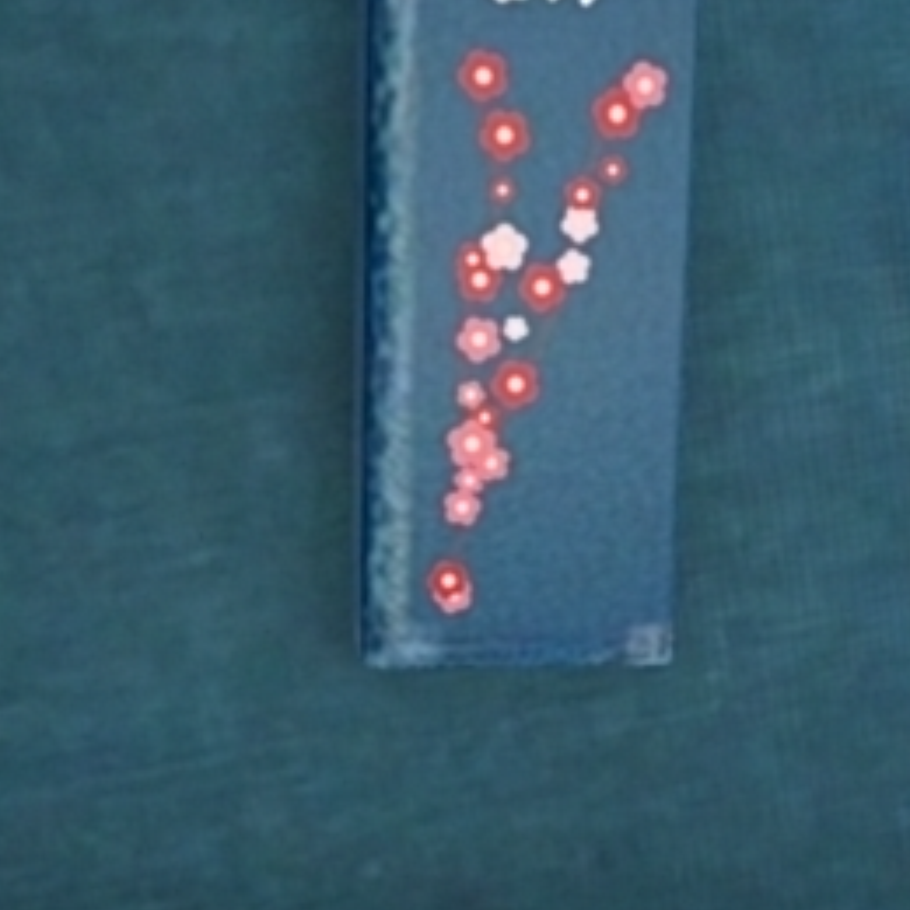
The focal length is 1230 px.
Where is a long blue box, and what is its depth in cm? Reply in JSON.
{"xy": [470, 211], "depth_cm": 19.8}
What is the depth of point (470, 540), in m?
0.205
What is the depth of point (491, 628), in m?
0.208
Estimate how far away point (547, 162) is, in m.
0.199
